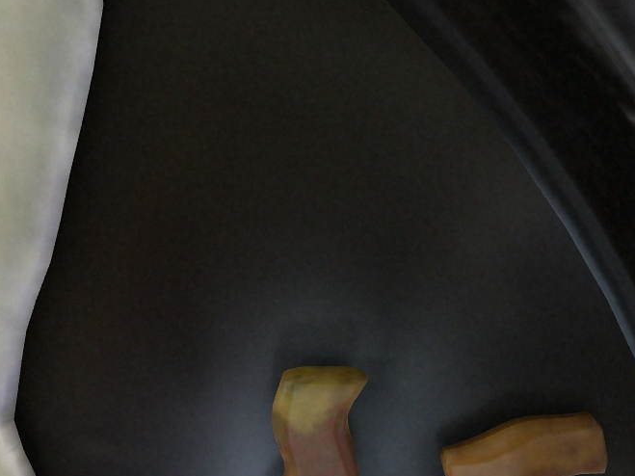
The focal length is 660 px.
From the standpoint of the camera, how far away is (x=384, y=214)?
0.12 metres

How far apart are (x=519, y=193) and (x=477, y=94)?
20 mm

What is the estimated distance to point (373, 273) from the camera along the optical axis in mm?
123

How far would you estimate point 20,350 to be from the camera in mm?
116

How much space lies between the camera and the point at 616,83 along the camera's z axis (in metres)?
0.09

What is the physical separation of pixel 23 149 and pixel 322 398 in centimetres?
6.6

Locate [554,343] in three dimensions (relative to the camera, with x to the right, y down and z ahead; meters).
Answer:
(0.046, 0.021, 0.130)

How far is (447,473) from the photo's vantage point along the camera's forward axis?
0.428 ft

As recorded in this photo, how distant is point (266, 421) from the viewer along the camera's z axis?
0.13 meters

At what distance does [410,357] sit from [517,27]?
6.4cm

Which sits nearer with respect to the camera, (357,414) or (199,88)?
(199,88)

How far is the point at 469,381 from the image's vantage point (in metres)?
0.13

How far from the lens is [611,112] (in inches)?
3.70

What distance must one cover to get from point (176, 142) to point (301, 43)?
2.7cm

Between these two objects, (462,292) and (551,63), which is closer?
(551,63)

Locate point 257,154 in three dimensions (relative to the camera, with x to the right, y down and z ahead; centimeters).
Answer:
(-1.0, -1.4, 11.5)

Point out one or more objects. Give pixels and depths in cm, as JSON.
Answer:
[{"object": "cooked meat slice", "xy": [325, 429], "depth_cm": 12.2}]

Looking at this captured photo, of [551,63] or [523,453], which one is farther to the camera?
[523,453]
